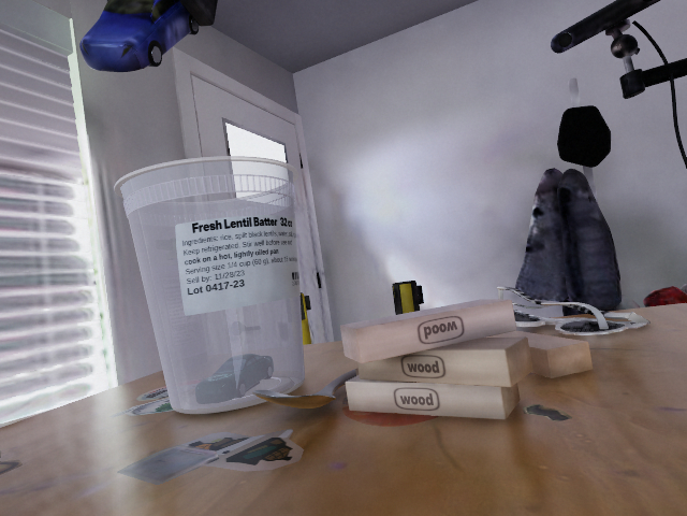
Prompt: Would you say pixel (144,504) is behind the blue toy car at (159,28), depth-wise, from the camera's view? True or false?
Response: False

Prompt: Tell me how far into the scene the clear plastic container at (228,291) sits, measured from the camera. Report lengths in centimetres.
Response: Close to 24.2 centimetres.

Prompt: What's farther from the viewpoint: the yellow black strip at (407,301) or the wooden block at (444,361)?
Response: The yellow black strip is deeper.

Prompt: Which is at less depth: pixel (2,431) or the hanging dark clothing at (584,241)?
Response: It looks like pixel (2,431) is nearer.

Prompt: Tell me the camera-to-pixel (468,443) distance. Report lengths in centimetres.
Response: About 15.5 centimetres.

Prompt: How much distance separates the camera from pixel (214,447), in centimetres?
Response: Around 19.1 centimetres.

